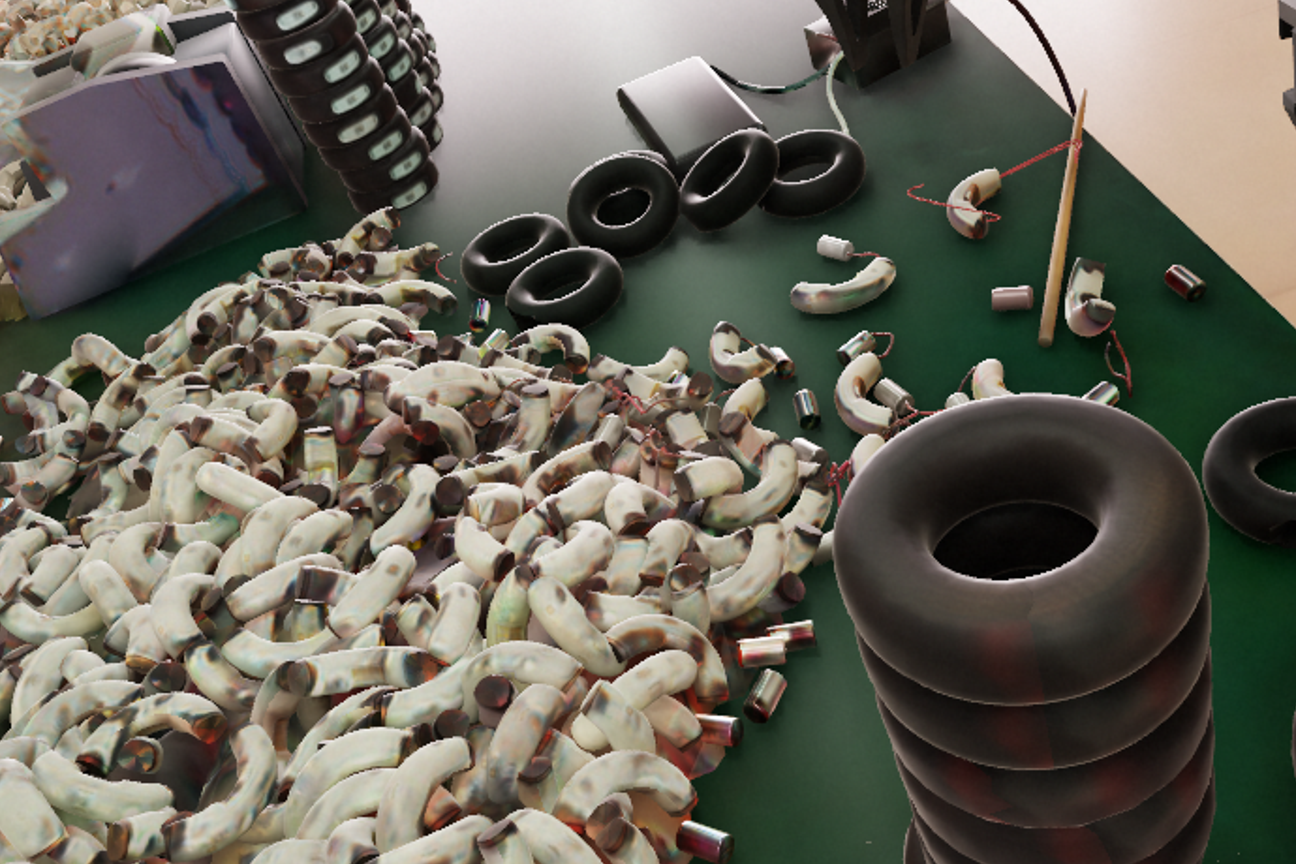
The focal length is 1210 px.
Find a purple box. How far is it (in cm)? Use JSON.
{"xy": [132, 143], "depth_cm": 89.3}
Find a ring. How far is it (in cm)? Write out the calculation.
Location: (900, 598)
Edge pixels: (832, 550), (1209, 550)
Apparent span = 1209 - 832 = 377 px
Actual span ≈ 6.7 cm
Distance = focal length × actual span / apparent span = 1210 × 6.7 / 377 = 21.5 cm
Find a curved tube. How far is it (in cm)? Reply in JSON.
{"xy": [1092, 320], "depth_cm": 54.6}
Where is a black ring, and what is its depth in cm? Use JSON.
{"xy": [1223, 485], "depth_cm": 45.9}
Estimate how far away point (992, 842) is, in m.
0.250
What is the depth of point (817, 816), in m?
0.427
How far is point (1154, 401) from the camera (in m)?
0.530
